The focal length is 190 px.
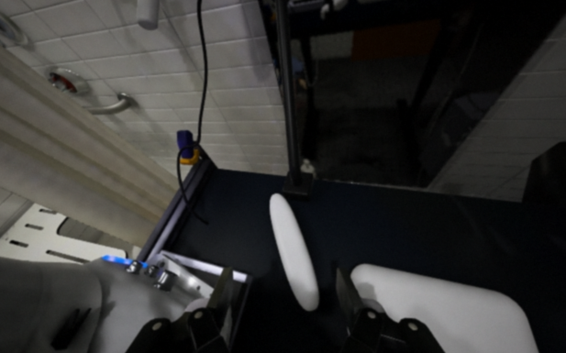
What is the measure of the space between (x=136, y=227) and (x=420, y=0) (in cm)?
115.6

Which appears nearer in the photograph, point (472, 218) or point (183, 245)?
point (472, 218)

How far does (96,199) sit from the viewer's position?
0.668 m

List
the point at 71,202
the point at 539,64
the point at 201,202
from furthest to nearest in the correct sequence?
the point at 71,202, the point at 539,64, the point at 201,202

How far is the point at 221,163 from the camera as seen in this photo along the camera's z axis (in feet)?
3.769

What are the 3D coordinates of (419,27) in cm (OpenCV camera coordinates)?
(30.9, -33.7, 43.0)

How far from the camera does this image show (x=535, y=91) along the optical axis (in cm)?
49.1

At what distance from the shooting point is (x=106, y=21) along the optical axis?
57.3 centimetres

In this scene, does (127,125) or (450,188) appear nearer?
(450,188)

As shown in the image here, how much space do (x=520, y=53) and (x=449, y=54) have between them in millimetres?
141

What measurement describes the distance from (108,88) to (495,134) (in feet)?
4.761

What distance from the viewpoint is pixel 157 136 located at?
3.427ft

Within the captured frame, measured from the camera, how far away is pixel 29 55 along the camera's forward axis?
753 millimetres

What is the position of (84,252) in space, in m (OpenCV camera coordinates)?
(-0.912, 0.349, 0.903)

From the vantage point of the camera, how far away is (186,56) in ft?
2.014

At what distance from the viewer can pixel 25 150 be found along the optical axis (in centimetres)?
59.2

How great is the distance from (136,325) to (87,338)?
0.108 ft
